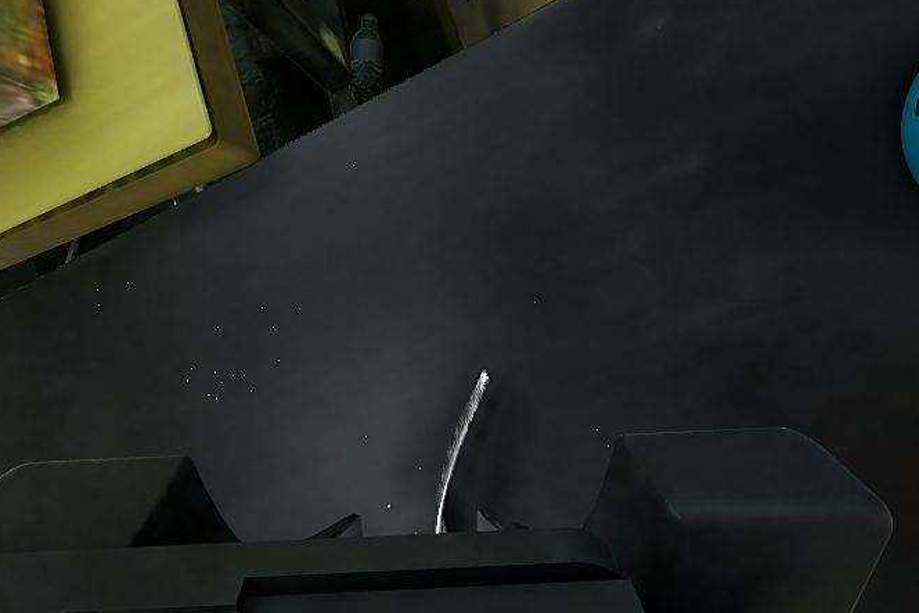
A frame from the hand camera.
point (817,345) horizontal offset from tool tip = 11.0 centimeters to the right
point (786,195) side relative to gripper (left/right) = right
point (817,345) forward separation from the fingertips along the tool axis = 0.6 centimeters
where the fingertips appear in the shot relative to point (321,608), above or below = above
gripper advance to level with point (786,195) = 2.5 centimeters
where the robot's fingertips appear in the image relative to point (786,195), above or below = below
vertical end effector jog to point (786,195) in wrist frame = 9.7 centimeters up
